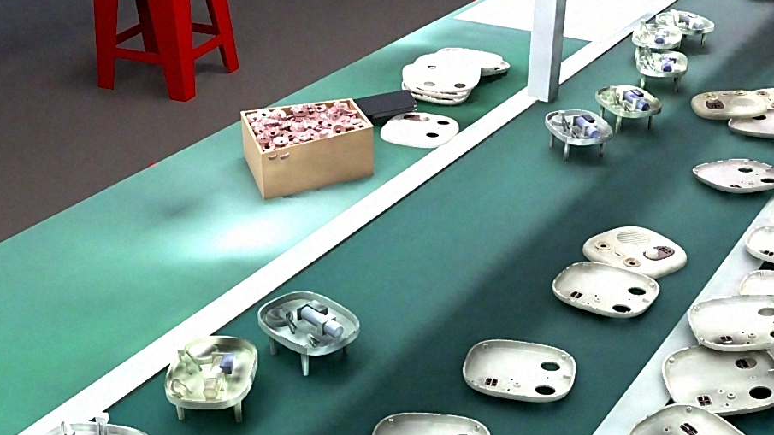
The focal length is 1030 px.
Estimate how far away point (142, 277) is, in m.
1.174
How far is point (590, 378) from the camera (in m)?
1.018
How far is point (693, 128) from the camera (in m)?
1.534
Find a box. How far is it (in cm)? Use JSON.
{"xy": [301, 157], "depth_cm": 132.7}
